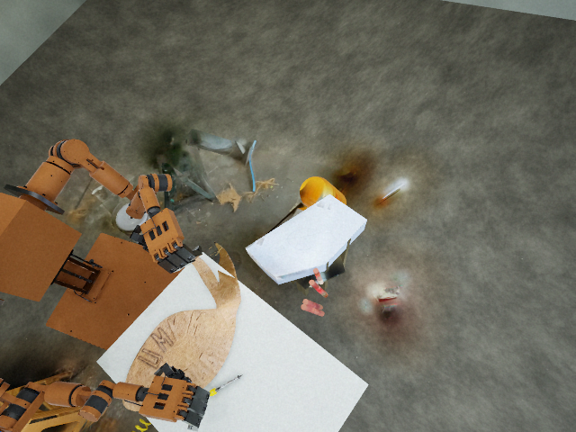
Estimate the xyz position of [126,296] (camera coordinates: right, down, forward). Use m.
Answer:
(-0.907, 0.452, 1.851)

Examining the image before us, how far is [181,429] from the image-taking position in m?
1.225

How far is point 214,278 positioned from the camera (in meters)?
1.463

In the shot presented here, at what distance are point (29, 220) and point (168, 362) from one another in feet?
2.400

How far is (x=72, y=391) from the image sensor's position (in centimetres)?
112.6

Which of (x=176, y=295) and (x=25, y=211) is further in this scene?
(x=176, y=295)

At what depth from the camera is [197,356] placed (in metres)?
1.327

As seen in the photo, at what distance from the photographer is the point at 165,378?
112.2cm

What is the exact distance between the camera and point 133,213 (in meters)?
1.443

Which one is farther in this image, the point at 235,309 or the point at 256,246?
the point at 256,246

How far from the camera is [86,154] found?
1300mm

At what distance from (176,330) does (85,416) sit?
403mm

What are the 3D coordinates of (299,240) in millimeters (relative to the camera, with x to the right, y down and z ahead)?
(56, 122, 1627)

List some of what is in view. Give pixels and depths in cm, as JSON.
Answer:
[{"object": "brown fish-shaped board", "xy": [194, 346], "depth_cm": 134.6}, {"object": "white rectangular block", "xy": [316, 231], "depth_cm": 164.0}]

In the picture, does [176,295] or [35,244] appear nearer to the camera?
[35,244]

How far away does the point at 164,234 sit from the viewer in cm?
110.0

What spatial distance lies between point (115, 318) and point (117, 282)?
0.668ft

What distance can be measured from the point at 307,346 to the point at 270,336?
0.508 ft
